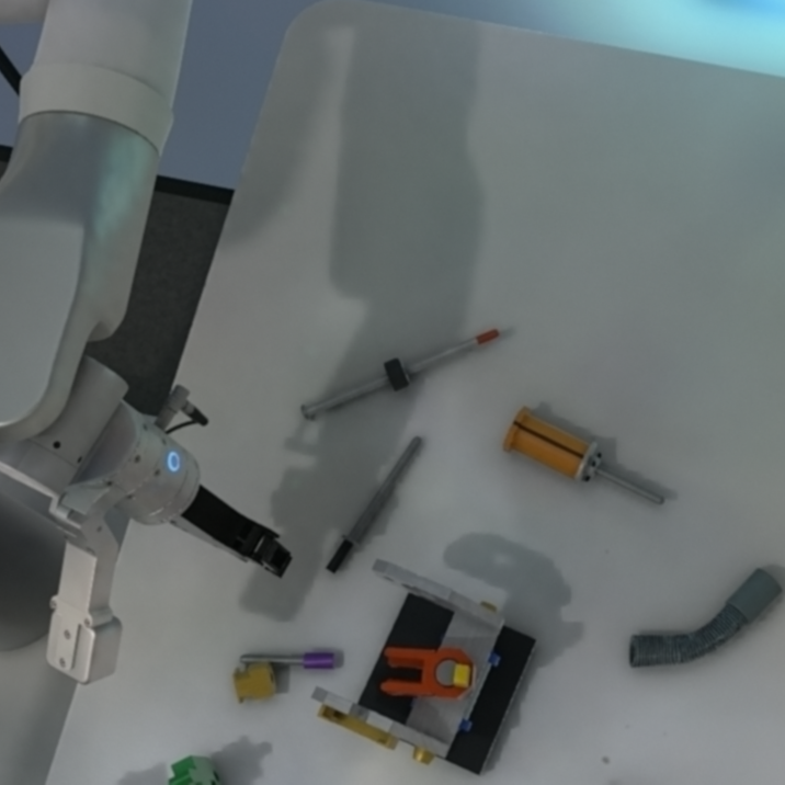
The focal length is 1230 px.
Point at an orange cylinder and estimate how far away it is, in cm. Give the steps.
Location: (528, 429)
Opposite edges: (509, 426), (663, 503)
Span in the image = sqrt((663 - 509)^2 + (503 - 426)^2) = 172 px
True span ≈ 14.1 cm
Distance = focal length * true span / span in the image = 1230 * 14.1 / 172 = 100.8 cm
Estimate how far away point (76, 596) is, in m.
0.786
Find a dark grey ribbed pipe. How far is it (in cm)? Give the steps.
Location: (648, 650)
Opposite edges: (630, 666), (780, 585)
Span in the image = sqrt((780 - 630)^2 + (666 - 585)^2) = 170 px
True span ≈ 13.6 cm
Distance = focal length * true span / span in the image = 1230 * 13.6 / 170 = 98.4 cm
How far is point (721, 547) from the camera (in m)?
1.021
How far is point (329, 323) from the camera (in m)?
1.082
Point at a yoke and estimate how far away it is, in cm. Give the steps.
Location: (422, 657)
Opposite edges: (427, 696), (431, 650)
Span in the image = sqrt((431 - 427)^2 + (696 - 650)^2) = 46 px
True span ≈ 3.2 cm
Distance = focal length * true span / span in the image = 1230 * 3.2 / 46 = 85.6 cm
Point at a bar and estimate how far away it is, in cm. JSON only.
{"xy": [345, 549], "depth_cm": 100.5}
